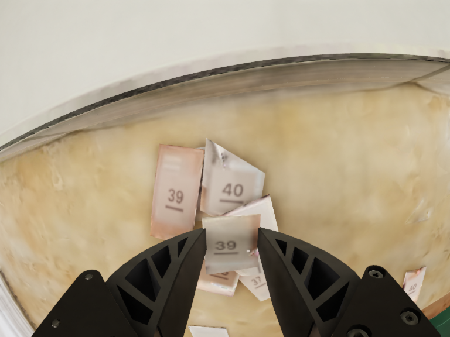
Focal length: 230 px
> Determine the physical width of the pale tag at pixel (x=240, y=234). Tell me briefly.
1.0 in wide.
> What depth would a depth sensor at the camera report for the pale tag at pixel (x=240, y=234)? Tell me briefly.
4.4 in, roughly.
